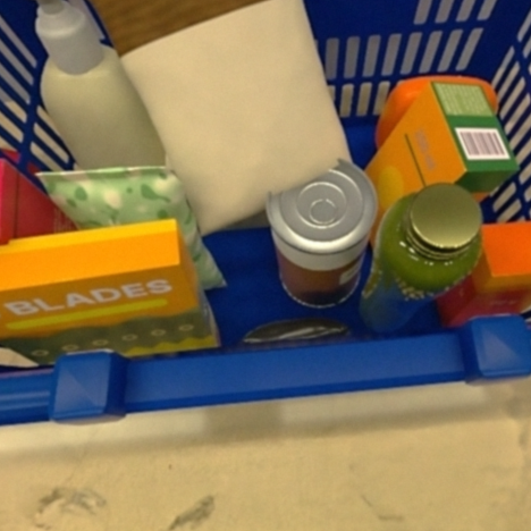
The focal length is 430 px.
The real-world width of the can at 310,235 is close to 6.5 cm.
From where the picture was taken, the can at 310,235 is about 25.3 cm away.
